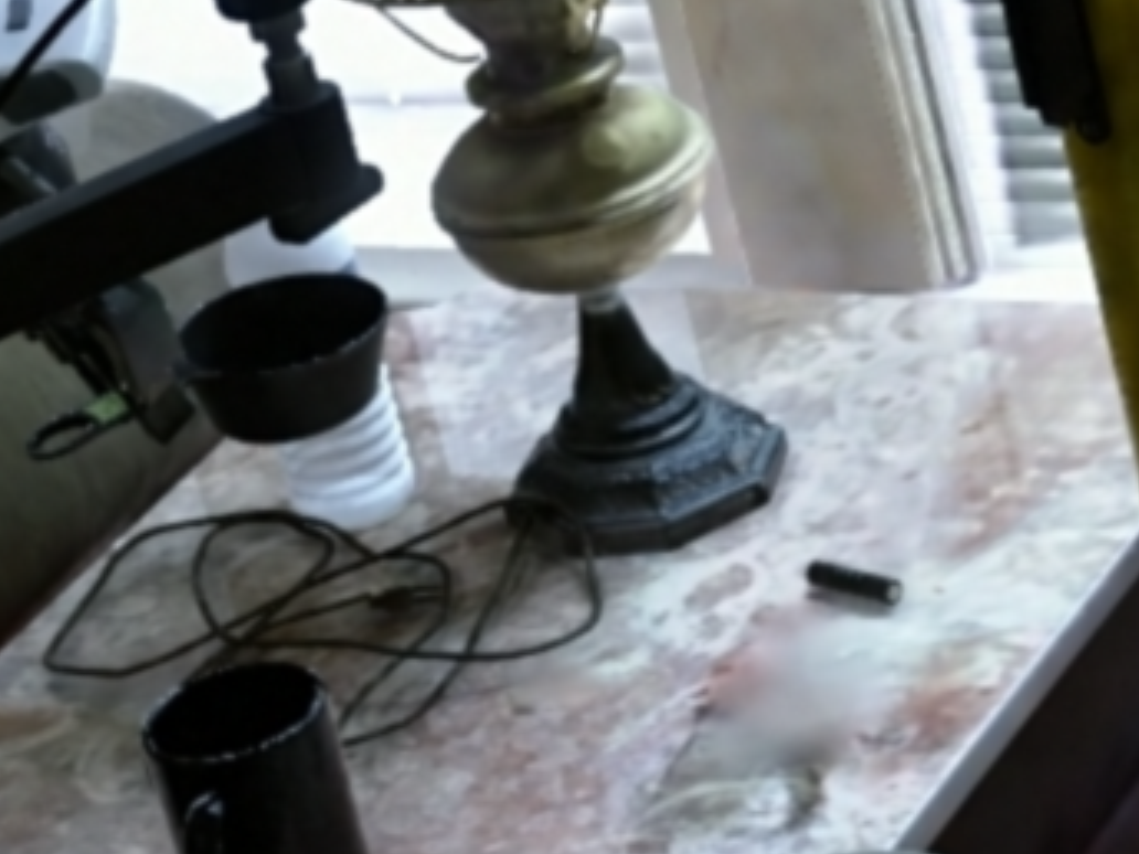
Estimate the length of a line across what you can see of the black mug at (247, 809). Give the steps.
Real size ≈ 8.1 cm
Opposite edges: (169, 833), (350, 778)
Size in pixels = √((350 - 169)² + (833 - 778)²) = 189 px
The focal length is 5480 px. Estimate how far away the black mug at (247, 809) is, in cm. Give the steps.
Distance from the camera = focal length × real size / size in pixels = 5480 × 8.1 / 189 = 234.9 cm
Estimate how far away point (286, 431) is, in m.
2.243
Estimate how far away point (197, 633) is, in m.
2.633
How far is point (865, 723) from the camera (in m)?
2.399
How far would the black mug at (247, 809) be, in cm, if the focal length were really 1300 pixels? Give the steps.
Distance from the camera = focal length × real size / size in pixels = 1300 × 8.1 / 189 = 55.7 cm
